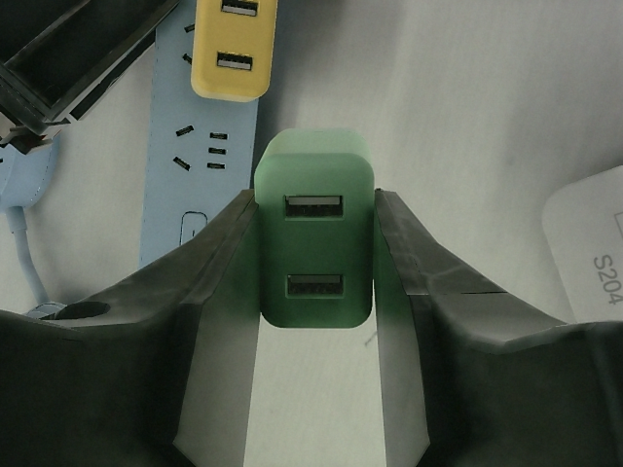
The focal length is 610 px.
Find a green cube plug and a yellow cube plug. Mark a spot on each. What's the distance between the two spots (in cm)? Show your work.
Green cube plug: at (296, 254), depth ~ 13.4 cm
Yellow cube plug: at (245, 76), depth ~ 21.3 cm
Difference in the image plane ~ 6.2 cm
Depth difference = 21.3 - 13.4 = 7.9 cm
Distance = sqrt(difference in the image plane**2 + depth difference**2) = sqrt(6.2**2 + 7.9**2) = 10.0 cm
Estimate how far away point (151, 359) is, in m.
0.070
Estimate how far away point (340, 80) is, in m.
0.259
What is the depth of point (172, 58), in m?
0.251
